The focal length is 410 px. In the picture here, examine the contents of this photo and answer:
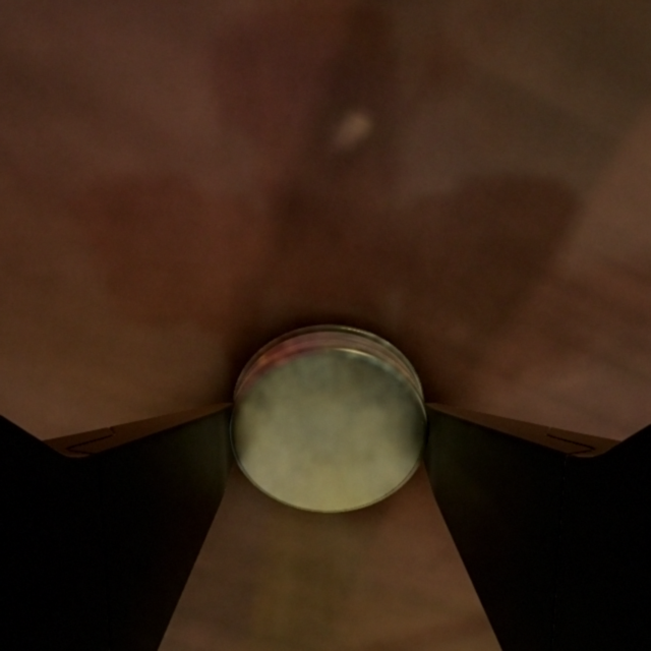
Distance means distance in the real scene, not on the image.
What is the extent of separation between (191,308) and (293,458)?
40 mm

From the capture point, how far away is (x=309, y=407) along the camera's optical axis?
0.085 m

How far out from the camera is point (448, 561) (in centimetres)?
12.2

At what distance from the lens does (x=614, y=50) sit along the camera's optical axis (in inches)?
2.93

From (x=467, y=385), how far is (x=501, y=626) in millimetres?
50

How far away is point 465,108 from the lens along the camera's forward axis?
0.256 feet

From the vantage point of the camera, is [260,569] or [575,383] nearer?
[575,383]

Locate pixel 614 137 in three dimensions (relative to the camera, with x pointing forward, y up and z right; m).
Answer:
(0.080, 0.036, 0.056)

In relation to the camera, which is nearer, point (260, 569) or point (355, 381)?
point (355, 381)

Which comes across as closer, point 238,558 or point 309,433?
point 309,433

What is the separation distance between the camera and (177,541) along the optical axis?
0.215ft

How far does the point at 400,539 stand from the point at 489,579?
60mm

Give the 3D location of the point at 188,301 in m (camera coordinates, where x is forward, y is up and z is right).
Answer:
(0.093, 0.005, -0.031)

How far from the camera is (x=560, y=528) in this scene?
0.047 meters

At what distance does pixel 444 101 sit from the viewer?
0.254 ft

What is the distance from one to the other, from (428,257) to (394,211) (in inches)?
0.49

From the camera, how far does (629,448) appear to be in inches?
1.50

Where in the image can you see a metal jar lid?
[347,390]
